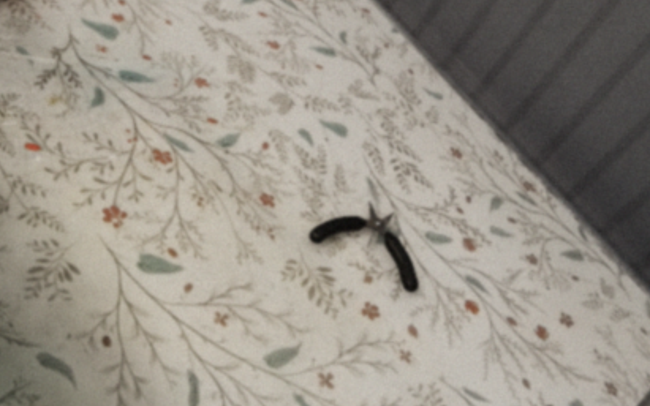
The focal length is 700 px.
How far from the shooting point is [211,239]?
0.547 meters

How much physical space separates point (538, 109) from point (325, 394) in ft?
1.545

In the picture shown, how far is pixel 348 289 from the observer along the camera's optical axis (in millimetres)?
568

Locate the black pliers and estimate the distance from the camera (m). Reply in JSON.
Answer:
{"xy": [405, 270], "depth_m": 0.591}

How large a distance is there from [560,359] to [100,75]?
0.472m

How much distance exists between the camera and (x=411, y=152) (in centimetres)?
71.9

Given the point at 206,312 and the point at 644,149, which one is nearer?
the point at 206,312

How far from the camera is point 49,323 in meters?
0.455

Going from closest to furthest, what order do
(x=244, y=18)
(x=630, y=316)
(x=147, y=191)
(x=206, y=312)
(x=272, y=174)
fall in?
(x=206, y=312) → (x=147, y=191) → (x=272, y=174) → (x=630, y=316) → (x=244, y=18)

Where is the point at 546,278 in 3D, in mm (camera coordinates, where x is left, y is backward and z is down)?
(-221, -677, 75)

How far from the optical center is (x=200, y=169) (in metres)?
0.589

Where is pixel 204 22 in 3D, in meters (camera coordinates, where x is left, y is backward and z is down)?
(0.118, -0.716, -0.178)

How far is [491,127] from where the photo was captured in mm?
844

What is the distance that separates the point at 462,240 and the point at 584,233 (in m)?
0.180

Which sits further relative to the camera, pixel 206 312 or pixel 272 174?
pixel 272 174

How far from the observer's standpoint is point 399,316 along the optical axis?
571 mm

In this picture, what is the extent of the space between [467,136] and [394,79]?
4.09 inches

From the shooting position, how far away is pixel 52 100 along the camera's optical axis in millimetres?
574
